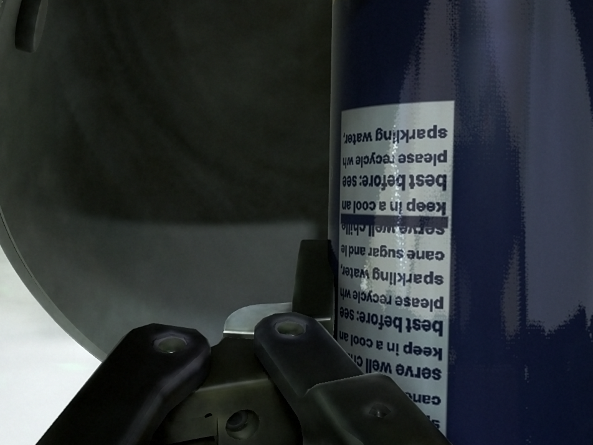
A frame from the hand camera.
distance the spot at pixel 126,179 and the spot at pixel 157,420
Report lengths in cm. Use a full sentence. The spot at pixel 126,179 and the spot at pixel 157,420 sit about 10.2 centimetres from each other.
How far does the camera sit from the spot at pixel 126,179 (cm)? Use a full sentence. The range from the camera to the spot at pixel 126,179 is 19.6 centimetres.
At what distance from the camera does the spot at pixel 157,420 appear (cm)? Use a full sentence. The image puts the spot at pixel 157,420 at a depth of 10.4 centimetres.
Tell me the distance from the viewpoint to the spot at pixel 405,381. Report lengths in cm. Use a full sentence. From where the picture was taken, the spot at pixel 405,381 is about 13.0 centimetres away.
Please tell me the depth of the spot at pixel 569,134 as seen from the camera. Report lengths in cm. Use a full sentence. The distance between the lens and the spot at pixel 569,134 is 12.5 centimetres.
